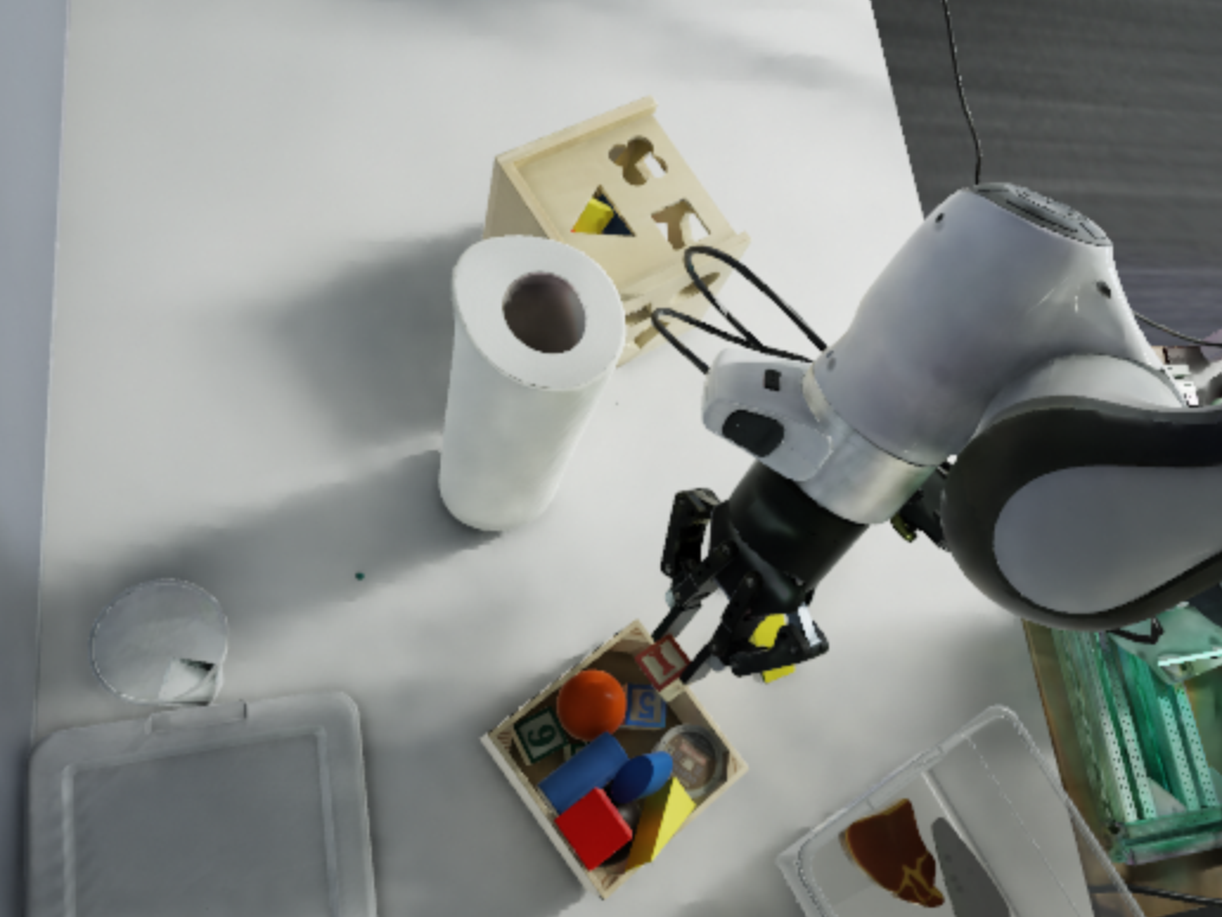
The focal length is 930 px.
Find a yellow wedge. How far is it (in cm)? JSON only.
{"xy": [669, 804], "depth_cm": 62.7}
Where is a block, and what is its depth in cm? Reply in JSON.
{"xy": [669, 685], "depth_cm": 61.1}
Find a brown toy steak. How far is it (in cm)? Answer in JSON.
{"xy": [879, 839], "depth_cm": 70.9}
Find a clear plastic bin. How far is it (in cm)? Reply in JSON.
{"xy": [995, 761], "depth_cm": 68.9}
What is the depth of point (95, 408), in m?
0.67
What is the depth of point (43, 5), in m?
0.70
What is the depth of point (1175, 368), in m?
1.07
